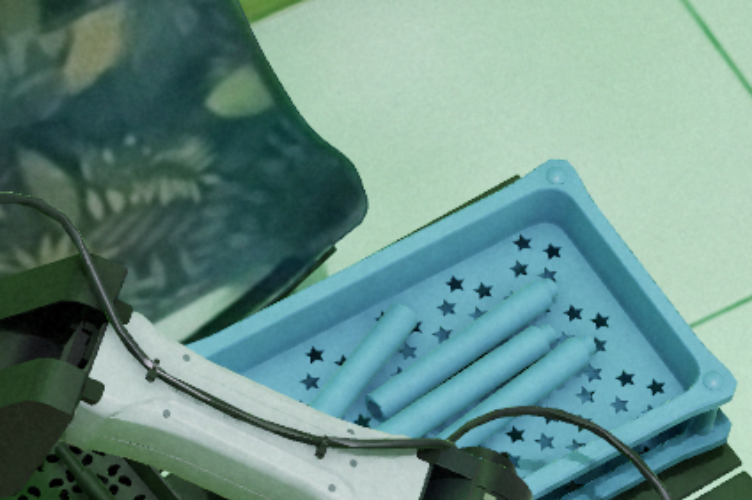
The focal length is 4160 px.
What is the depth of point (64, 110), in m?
2.894
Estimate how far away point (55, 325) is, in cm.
212.7
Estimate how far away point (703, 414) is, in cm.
240.5
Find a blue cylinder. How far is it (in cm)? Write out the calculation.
Location: (415, 378)
Edges: (370, 413), (554, 284)
Apparent span = sqrt((554 - 370)^2 + (413 - 284)^2) = 225 px
Actual span ≈ 13.6 cm
Depth = focal length * actual span / apparent span = 4160 * 13.6 / 225 = 251.4 cm
